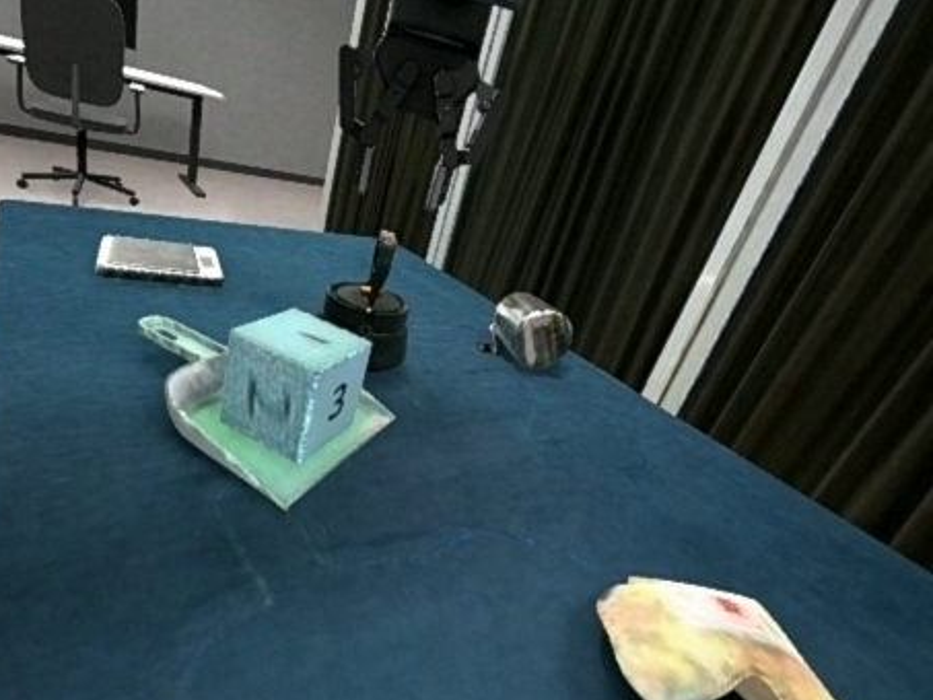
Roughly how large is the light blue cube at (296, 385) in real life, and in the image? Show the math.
Real size ≈ 10.0 cm
Endpoints: (226, 355), (356, 412)
Apparent size = √((356 - 226)² + (412 - 355)²) = 142 px
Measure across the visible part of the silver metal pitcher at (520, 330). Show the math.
Real size ≈ 9.5 cm
Endpoints: (493, 317), (566, 353)
Apparent size = √((566 - 493)² + (353 - 317)²) = 81 px
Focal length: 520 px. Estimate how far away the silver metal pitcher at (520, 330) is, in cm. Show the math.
Distance from the camera = focal length · real size / apparent size = 520 · 9.5 / 81 = 61.0 cm
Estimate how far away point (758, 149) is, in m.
0.670
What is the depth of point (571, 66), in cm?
84.5
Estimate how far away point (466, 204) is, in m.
1.037
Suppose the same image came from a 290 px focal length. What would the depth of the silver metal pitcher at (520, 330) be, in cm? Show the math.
Distance from the camera = focal length · real size / apparent size = 290 · 9.5 / 81 = 34.0 cm
